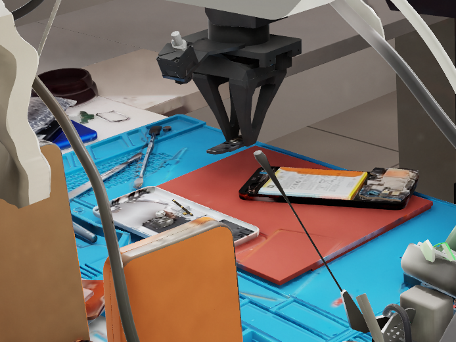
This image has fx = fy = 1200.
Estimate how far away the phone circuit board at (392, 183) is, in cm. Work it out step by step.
Physical span: about 4.6 cm
Endpoints: (367, 182), (415, 185)
Span in the image = sqrt((415 - 367)^2 + (185 - 182)^2) = 48 px
Distance = focal length * physical span / span in the image = 1200 * 4.6 / 48 = 115.0 cm
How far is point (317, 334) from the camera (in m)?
0.914
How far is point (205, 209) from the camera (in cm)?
112.4
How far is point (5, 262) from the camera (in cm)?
84.7
